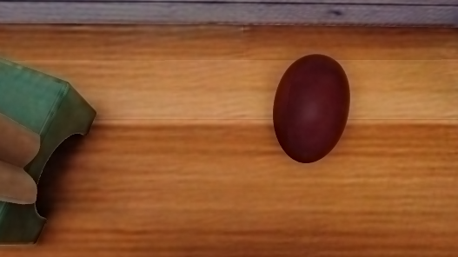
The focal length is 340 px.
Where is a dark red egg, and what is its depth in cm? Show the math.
Position in the image: (308, 85)
Edge pixels: (311, 53), (311, 162)
Size in the image = 162 - 53 = 109 px
Physical size ≈ 4.6 cm
Distance = focal length * physical size / size in the image = 340 * 4.6 / 109 = 14.3 cm
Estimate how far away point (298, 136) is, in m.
0.135
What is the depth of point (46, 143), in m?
0.118
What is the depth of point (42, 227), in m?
0.135
